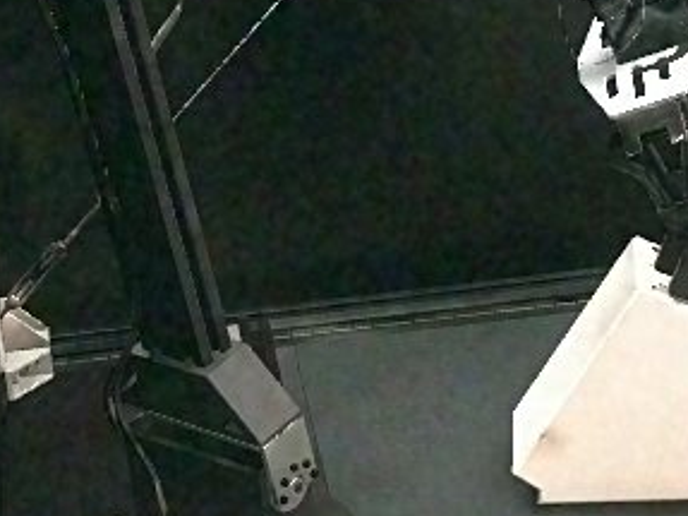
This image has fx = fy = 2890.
the surface at (20, 351) z-depth - 5.9 feet
the surface at (614, 212) depth estimate - 6.0 feet
the surface at (631, 162) distance to camera - 4.9 feet
distance the surface at (224, 85) to the surface at (631, 162) - 1.1 feet
the surface at (224, 85) depth (from camera) - 5.7 feet
real distance the surface at (677, 320) to the surface at (614, 212) - 0.9 feet
estimated 3D distance, the surface at (20, 351) to the surface at (27, 488) - 0.4 feet
depth at the surface at (677, 320) - 5.1 feet
